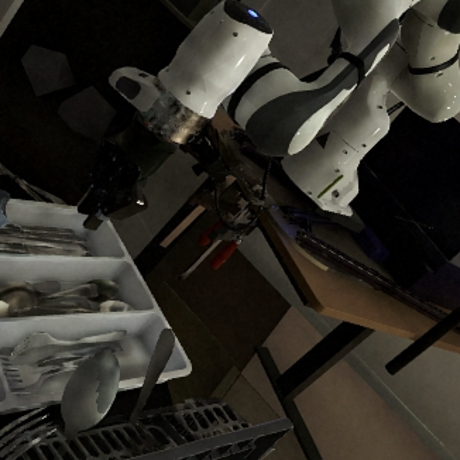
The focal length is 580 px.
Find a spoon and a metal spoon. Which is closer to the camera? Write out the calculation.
Spoon: at (20, 304), depth ≈ 68.8 cm
Metal spoon: at (83, 411), depth ≈ 45.2 cm
Depths: 45.2 < 68.8
Answer: metal spoon
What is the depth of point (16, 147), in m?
2.42
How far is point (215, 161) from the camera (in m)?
0.76
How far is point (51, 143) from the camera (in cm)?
263.9
